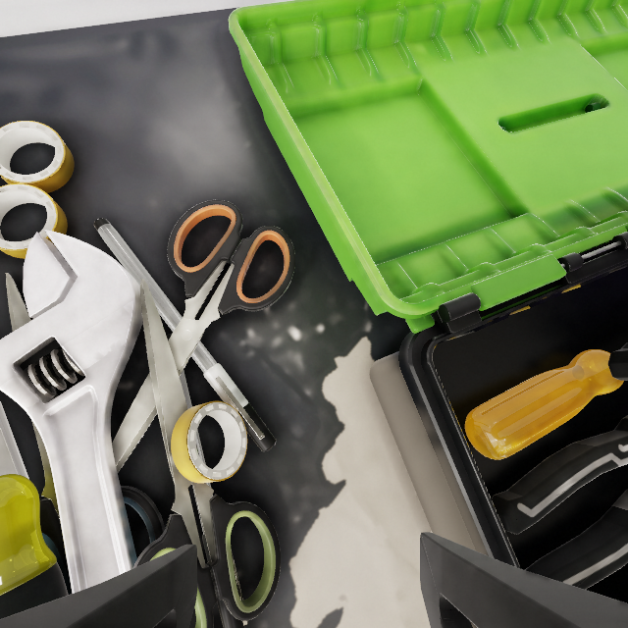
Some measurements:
In this picture, the orange handled scissors at (223, 297) are left of the gripper or right? Left.
Check: the silver adjustable wrench at (100, 320) lies to the left of the end effector? Return a boolean. True
Exercise: find the lateral displacement from the fingertips to the small tape roll at (57, 172). Left 130 mm.
how far left-right is the green handled scissors at (213, 583) relative to the hand Left 43 mm.
which way to nudge the arm for the spot at (113, 6), left or right Left.
Move the end effector until it points at the orange handled screwdriver at (545, 398) — how far in each direction, sideways and vertical? Right 126 mm / up 17 mm.
Is the spot at (441, 257) left or right of the gripper, and by how much? Right 65 mm.
The spot at (280, 5): how do the jaws need to move on all three axes to get there? Left 18 mm / up 238 mm / forward 120 mm.
